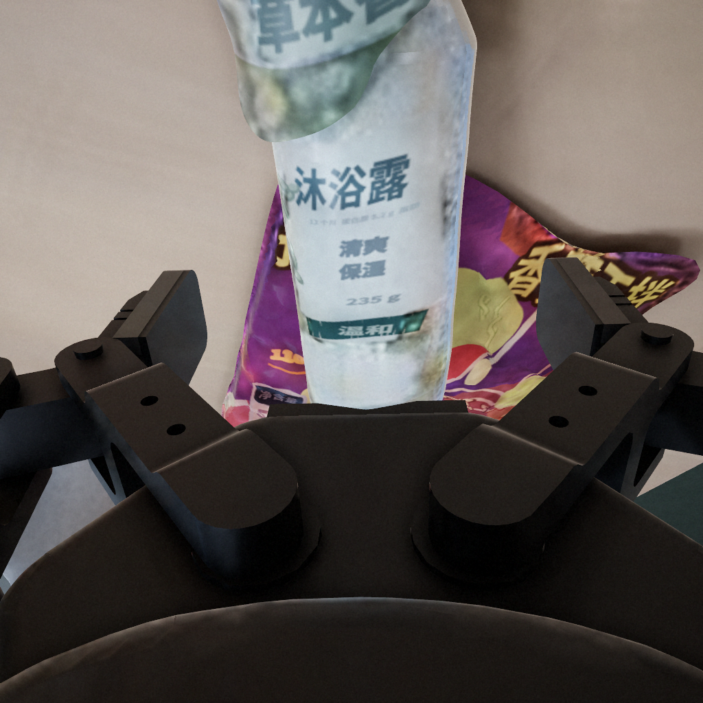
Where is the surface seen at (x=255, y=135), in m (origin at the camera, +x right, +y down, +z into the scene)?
(-0.041, -0.091, 0.251)

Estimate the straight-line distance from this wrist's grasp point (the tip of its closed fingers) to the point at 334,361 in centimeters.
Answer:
10.7

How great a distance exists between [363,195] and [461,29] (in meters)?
0.06

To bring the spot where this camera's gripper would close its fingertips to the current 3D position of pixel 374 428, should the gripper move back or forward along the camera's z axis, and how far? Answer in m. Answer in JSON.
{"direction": "back", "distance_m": 0.069}

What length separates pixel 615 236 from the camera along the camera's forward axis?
29.7 centimetres

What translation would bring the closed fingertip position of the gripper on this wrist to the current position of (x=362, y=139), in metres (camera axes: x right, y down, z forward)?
(-0.001, -0.052, 0.035)

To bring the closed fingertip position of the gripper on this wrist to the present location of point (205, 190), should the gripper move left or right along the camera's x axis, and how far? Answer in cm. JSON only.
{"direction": "left", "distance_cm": 7.2}

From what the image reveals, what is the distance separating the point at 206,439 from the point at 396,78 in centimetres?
14.0

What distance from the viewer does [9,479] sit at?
10.9 centimetres

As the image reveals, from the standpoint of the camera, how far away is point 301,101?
183 millimetres

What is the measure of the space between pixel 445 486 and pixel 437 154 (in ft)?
0.51

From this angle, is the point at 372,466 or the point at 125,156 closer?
the point at 372,466

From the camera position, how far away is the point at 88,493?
1.516ft

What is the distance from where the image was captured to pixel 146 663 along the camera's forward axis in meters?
0.03

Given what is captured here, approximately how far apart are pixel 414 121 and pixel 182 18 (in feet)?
0.32

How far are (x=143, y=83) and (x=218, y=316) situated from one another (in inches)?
5.65

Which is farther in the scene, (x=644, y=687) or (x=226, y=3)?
(x=226, y=3)

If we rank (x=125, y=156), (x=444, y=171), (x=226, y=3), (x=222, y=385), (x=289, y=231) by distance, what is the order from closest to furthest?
(x=226, y=3) < (x=444, y=171) < (x=289, y=231) < (x=125, y=156) < (x=222, y=385)

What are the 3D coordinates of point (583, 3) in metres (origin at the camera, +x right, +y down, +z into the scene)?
(0.081, -0.121, 0.208)

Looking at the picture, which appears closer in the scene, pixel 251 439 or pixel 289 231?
pixel 251 439

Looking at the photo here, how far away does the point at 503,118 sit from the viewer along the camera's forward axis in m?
0.24

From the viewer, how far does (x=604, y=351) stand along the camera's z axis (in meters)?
0.10

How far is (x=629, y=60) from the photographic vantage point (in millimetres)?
224

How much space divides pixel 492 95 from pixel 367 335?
10.7cm

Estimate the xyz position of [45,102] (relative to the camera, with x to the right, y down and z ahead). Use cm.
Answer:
(-12.3, -10.0, 23.9)

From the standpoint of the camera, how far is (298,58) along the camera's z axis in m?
0.17

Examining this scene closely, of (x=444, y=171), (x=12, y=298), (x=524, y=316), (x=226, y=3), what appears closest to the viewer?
(x=226, y=3)
